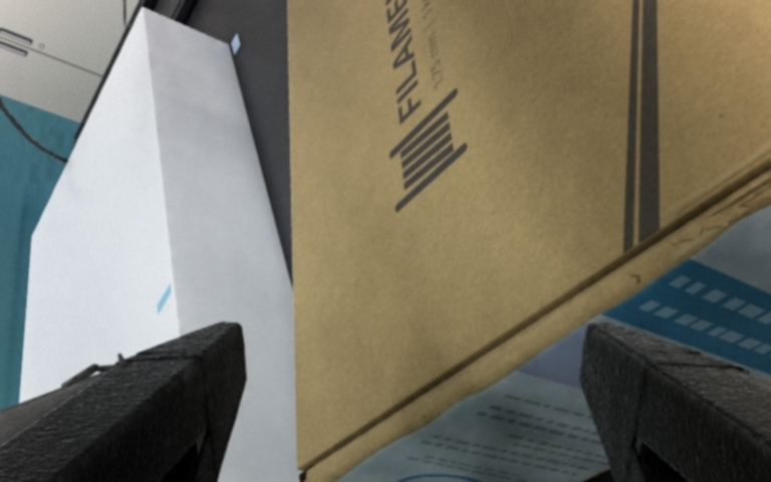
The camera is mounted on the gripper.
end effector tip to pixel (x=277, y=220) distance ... 342 mm
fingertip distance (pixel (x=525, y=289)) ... 52 mm
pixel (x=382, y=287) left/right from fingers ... left by 5 mm
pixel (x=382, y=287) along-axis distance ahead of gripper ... 84 mm
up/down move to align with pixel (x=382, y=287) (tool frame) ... down by 41 mm
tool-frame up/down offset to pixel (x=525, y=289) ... down by 16 mm
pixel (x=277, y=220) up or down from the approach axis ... down
